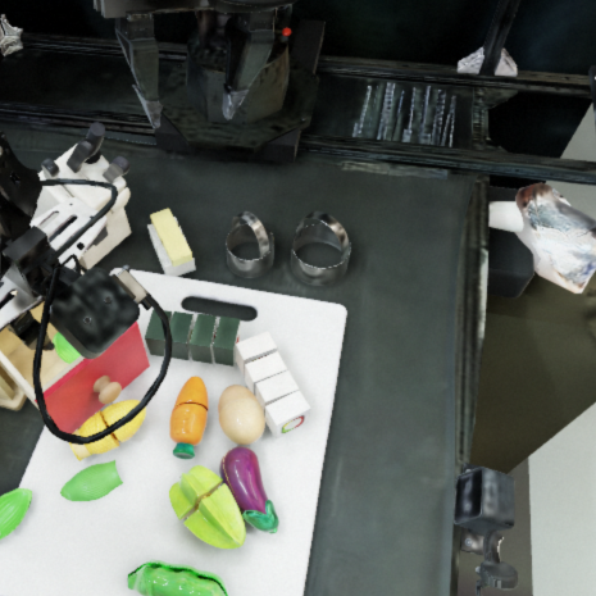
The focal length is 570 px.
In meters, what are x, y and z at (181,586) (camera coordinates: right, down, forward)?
(-0.094, 0.230, 0.435)

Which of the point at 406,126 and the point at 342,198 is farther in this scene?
the point at 406,126

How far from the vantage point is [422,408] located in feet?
1.913

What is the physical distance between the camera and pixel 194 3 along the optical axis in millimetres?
423

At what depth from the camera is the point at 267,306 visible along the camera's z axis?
0.628 m

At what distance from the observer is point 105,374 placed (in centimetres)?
51.3

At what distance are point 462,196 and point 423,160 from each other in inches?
2.73

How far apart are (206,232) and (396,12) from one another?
0.429 meters

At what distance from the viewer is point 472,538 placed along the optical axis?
0.518 m

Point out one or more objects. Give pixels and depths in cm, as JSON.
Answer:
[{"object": "green pea pod toy", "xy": [148, 585], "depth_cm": 43.2}, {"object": "small metal container", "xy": [262, 235], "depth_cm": 61.2}, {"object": "husk leaf", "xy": [3, 510], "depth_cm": 47.8}]

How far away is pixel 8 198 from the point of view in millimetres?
328

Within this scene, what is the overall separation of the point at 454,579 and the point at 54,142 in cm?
71.7

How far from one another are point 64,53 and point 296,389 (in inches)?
28.18

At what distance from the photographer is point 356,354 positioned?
0.612 meters

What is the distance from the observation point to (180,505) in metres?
0.472

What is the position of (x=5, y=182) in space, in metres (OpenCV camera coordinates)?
(-0.178, -0.071, 0.322)

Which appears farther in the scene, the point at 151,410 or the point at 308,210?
the point at 308,210

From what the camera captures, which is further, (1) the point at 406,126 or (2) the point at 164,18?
(2) the point at 164,18
